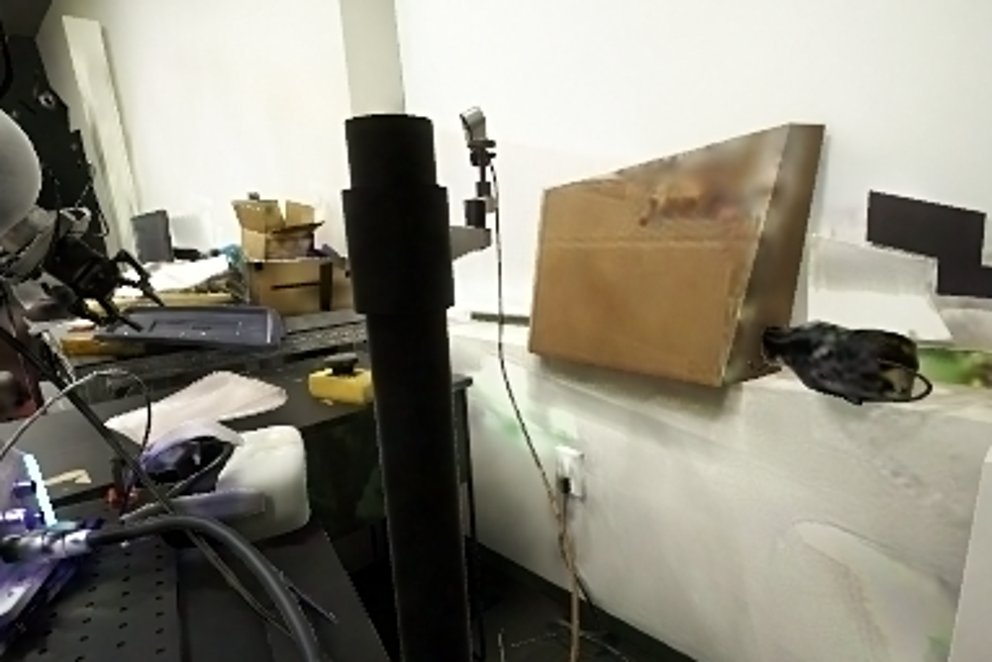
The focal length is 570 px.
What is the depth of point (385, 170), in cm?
19.4
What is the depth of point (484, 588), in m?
1.699
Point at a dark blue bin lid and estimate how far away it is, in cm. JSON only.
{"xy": [219, 325], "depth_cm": 141.9}
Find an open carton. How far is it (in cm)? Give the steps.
Position in the image: (255, 232)
Endpoints: (242, 227), (319, 227)
Span in the image = 319 − 242 = 77 px
Real span ≈ 22.8 cm
Distance from the camera = focal length × real span / span in the image = 570 × 22.8 / 77 = 168.8 cm
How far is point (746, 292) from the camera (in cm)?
104.7
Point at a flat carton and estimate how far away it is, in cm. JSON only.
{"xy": [728, 232], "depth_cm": 107.3}
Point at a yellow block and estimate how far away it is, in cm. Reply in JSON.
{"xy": [338, 375], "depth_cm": 109.5}
